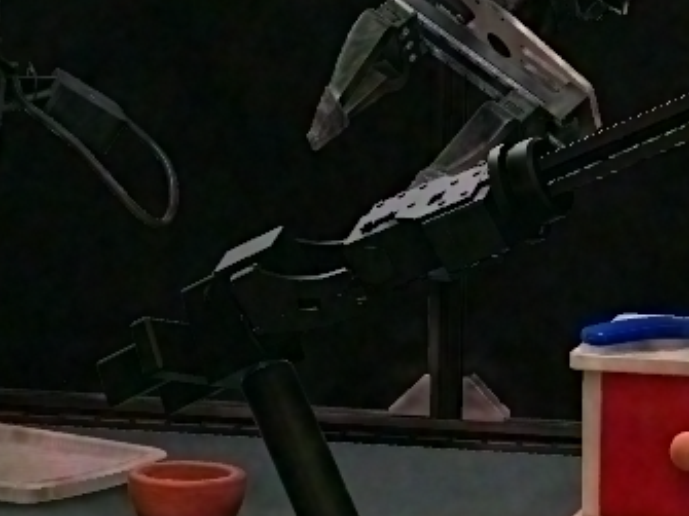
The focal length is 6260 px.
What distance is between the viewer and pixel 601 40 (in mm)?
3884

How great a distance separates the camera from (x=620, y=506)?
3649 mm

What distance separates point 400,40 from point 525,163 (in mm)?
584

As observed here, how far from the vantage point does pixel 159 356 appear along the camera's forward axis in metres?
2.995

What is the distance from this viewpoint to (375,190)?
393.4 cm

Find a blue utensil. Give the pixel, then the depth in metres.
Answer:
[609,336], 3.641 metres

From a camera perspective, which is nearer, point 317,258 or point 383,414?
point 317,258

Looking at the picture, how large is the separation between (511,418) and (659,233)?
5.95 inches

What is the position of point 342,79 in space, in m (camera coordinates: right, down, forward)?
(-0.001, -0.100, 3.483)

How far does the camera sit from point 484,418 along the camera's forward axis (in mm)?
3914

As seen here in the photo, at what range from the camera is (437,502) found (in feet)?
12.301

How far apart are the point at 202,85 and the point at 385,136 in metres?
0.122

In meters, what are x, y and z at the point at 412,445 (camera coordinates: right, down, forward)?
(0.043, 0.117, 3.927)

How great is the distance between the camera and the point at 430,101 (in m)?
3.917

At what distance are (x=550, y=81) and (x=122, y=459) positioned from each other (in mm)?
493

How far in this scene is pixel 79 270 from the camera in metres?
3.990
